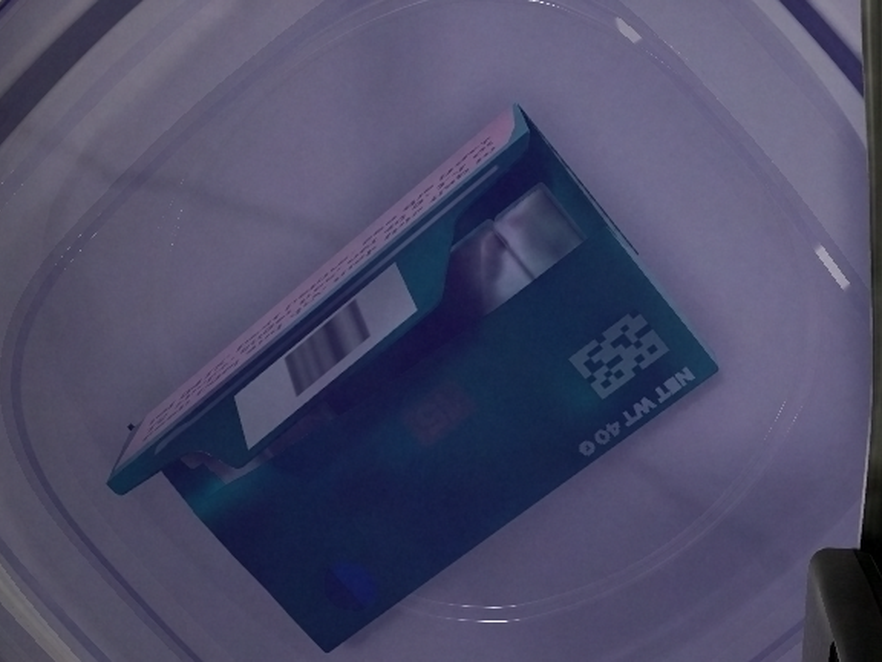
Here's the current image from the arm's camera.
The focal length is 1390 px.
the clear container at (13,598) distance along gripper axis: 42 mm
left or right from the jaws to the clear container: Left
